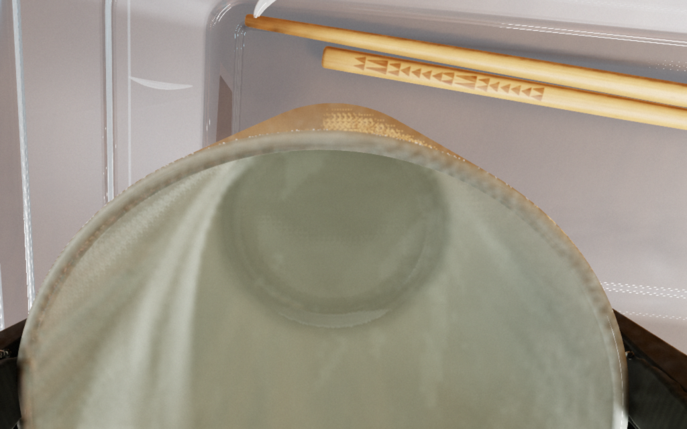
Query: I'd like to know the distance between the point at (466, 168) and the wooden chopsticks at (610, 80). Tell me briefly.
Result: The distance of the point at (466, 168) from the wooden chopsticks at (610, 80) is about 15.6 cm.
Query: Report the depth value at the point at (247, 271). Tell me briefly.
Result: The z-distance from the camera to the point at (247, 271) is 15.7 cm.
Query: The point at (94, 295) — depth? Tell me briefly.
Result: The distance between the lens and the point at (94, 295) is 8.7 cm.
